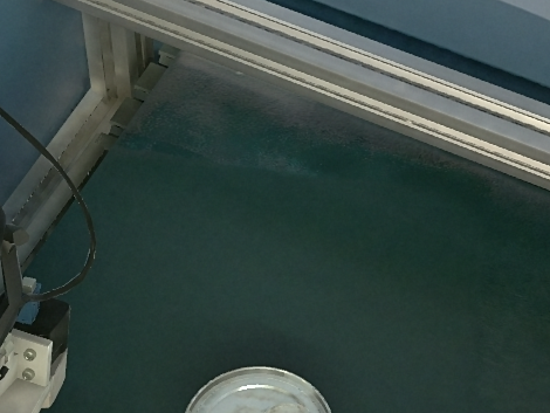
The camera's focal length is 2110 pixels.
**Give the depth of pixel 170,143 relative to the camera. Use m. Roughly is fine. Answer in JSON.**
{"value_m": 1.19}

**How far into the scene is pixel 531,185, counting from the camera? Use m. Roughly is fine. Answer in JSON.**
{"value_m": 1.17}

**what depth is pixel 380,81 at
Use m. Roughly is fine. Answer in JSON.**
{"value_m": 1.10}

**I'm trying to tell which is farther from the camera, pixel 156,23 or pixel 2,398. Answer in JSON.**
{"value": "pixel 156,23"}

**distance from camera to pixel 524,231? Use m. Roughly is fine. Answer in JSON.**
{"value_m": 1.15}

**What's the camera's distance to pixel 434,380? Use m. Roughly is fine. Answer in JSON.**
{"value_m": 1.10}

